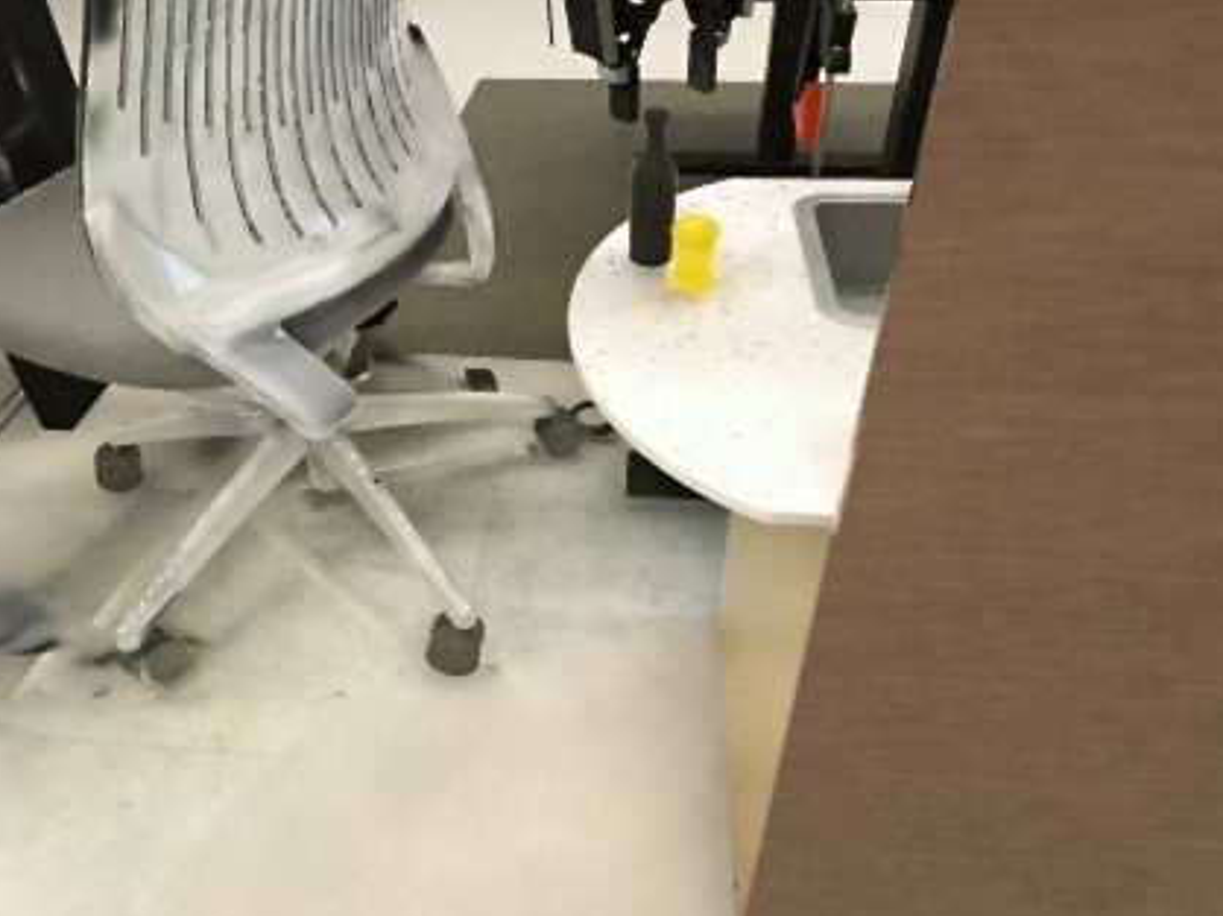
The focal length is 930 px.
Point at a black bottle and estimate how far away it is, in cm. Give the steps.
Pixel: (650, 235)
Edges: (653, 108), (653, 265)
Apparent size = 265 - 108 = 157 px
Real size ≈ 10.9 cm
Depth = focal length × real size / apparent size = 930 × 10.9 / 157 = 64.6 cm
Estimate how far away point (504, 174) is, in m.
2.08
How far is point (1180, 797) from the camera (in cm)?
59.8
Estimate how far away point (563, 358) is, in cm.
153.9
